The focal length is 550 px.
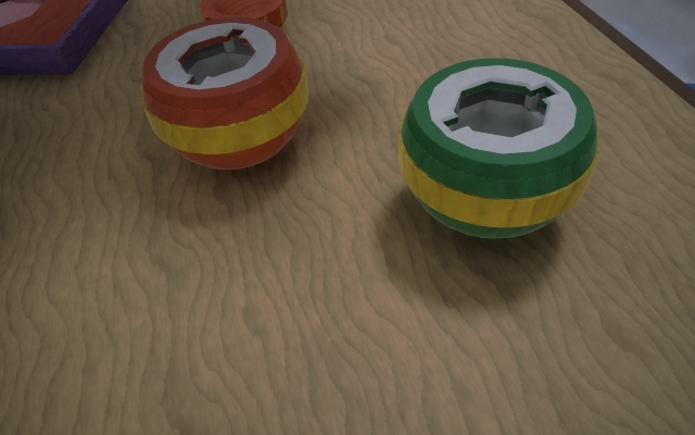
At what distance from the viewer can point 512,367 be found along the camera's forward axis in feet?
0.54

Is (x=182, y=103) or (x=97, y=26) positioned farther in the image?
(x=97, y=26)

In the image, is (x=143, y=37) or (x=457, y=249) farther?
(x=143, y=37)

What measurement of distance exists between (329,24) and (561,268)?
7.66 inches

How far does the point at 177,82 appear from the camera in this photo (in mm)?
196

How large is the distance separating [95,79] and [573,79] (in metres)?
0.24

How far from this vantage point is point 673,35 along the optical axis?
1.070 feet

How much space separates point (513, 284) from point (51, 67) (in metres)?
0.26

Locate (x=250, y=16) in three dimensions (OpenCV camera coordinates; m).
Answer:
(-0.050, -0.103, 0.281)

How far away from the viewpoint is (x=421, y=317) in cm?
17.9

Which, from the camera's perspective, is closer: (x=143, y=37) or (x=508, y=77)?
(x=508, y=77)

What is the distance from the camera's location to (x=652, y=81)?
255mm

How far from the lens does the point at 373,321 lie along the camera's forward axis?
179 mm

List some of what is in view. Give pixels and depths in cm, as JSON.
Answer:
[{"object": "green ornament", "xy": [540, 151], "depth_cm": 15.8}, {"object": "round red container", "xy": [245, 112], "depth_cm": 19.3}]

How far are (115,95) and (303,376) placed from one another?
18.7 cm

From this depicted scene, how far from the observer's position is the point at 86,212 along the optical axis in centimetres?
22.2

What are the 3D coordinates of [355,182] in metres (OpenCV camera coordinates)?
(0.003, -0.014, 0.223)

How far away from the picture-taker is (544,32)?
0.948 feet
